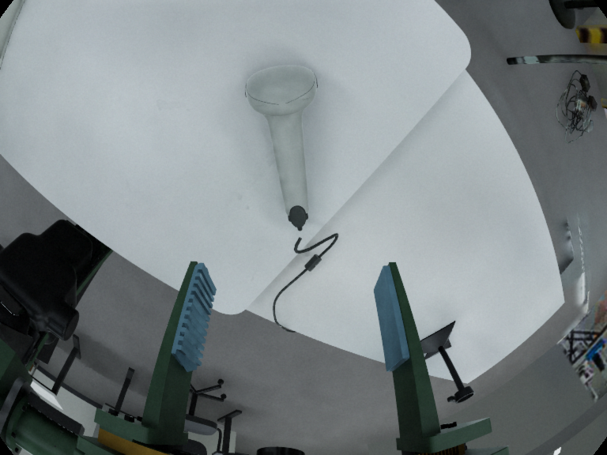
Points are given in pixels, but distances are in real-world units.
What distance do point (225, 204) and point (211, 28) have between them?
0.743ft

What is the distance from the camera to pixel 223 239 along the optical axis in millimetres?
352

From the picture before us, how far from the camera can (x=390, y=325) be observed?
0.326ft

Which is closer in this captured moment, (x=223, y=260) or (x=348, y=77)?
(x=348, y=77)

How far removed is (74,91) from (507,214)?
0.783 m

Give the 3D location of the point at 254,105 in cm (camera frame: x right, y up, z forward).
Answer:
(-4.5, 11.2, 21.2)

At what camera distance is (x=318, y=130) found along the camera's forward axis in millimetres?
287

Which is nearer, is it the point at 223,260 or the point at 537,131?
the point at 223,260

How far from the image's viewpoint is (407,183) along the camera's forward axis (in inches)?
14.21

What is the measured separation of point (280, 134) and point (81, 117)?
0.307 m

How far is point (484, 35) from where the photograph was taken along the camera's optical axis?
762 millimetres

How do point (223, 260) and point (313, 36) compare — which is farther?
point (223, 260)

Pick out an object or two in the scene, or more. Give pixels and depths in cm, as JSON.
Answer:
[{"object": "black scanner stand", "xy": [431, 347], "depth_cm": 56.8}, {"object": "white scanner", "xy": [295, 83], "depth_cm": 20.4}]

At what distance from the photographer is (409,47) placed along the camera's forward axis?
0.236 meters

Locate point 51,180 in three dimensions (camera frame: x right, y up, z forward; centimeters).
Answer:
(-43.3, 8.1, 27.8)

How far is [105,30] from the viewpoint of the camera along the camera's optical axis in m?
0.189

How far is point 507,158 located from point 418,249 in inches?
9.52

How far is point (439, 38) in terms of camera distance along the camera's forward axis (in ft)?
0.745
